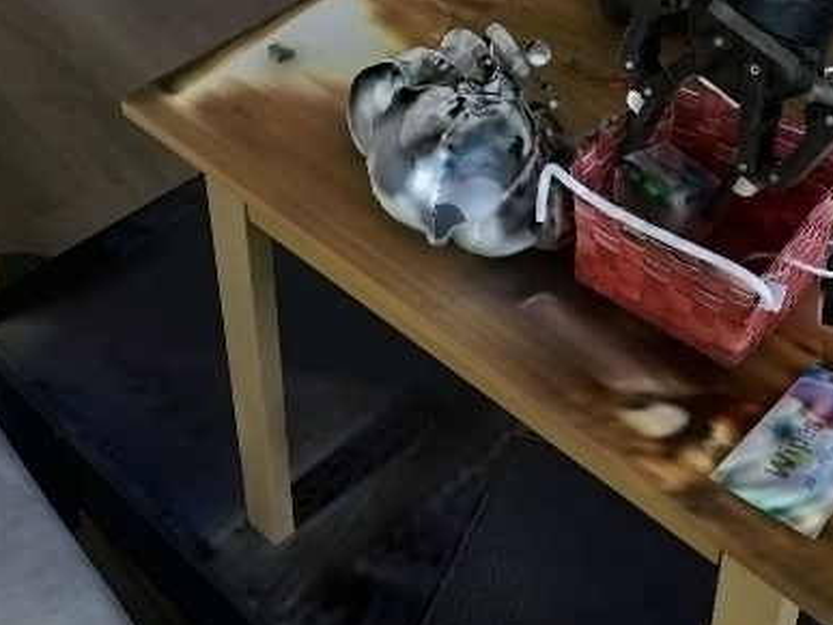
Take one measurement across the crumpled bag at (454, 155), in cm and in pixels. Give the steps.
True span: about 12.4 cm
Opposite edges: (372, 183), (559, 121)
Span in pixels = sqrt((559 - 372)^2 + (183 - 121)^2) = 197 px
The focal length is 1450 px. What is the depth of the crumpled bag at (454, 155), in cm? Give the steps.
Distance from the camera = focal length * true span / span in pixels = 1450 * 12.4 / 197 = 91.3 cm
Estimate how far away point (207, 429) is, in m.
1.500
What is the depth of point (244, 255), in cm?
109.2
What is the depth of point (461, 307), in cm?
88.5
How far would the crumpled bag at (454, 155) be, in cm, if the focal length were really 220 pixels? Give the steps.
Distance from the camera = focal length * true span / span in pixels = 220 * 12.4 / 197 = 13.8 cm
